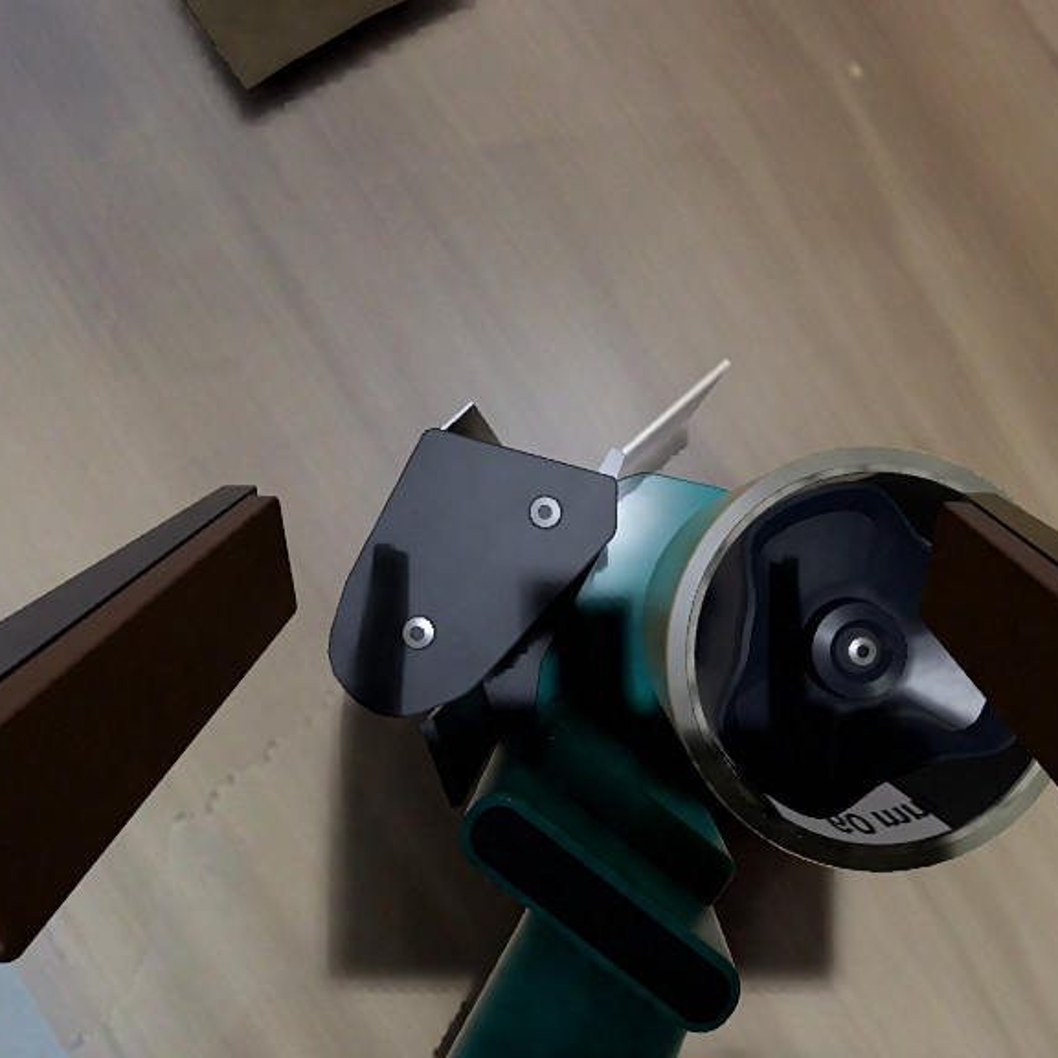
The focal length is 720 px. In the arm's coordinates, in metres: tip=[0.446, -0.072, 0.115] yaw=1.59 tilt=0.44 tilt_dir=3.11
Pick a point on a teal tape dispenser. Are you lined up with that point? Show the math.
Teal tape dispenser: pixel (610, 827)
Spot straight below the gripper: (593, 559)
Error right in the picture ≈ 0.004 m
Error up in the picture ≈ -0.063 m
Picture right, in the arm's axes = (cos(yaw), sin(yaw)) = (cos(1.59), sin(1.59)) = (-0.019, 1.000)
Picture up, in the arm's axes = (-sin(yaw), cos(yaw)) = (-1.000, -0.019)
Move = error right * picture right + error up * picture up = 0.004 * (-0.019, 1.000) + (-0.063) * (-1.000, -0.019) = (0.063, 0.005) m
Goal = tip + move = (0.446, -0.072) + (0.063, 0.005) = (0.509, -0.067) m
Length of the move = sqrt(0.063^2 + 0.005^2) = 0.063 m
Lined up (within 0.02 m)? 0.063 >= 0.02, so no
